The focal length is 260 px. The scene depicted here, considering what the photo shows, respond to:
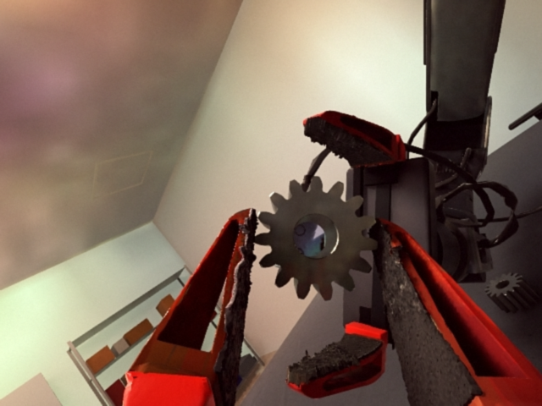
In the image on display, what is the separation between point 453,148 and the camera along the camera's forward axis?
0.411 metres

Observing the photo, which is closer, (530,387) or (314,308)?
(530,387)

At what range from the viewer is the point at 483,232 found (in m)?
0.506

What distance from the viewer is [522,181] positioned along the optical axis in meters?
0.556

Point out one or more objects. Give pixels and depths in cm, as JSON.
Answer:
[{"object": "gear", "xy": [295, 265], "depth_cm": 8.8}]

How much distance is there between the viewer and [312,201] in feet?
0.301

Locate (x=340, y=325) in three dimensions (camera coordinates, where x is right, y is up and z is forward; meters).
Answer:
(0.167, -0.297, 0.639)

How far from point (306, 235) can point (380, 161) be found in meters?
0.079

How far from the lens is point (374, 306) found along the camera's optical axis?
156 mm

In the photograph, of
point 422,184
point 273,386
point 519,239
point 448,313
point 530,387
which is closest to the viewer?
point 530,387

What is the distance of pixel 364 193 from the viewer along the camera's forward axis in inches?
6.83

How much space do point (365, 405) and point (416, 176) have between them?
0.360m

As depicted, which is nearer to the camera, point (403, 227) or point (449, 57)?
point (403, 227)

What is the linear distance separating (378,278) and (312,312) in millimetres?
802

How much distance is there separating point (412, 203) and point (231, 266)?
125mm

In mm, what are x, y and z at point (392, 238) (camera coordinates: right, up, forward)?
(40, -12, 86)

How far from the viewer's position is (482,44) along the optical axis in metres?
0.327

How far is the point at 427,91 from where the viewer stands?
0.397m
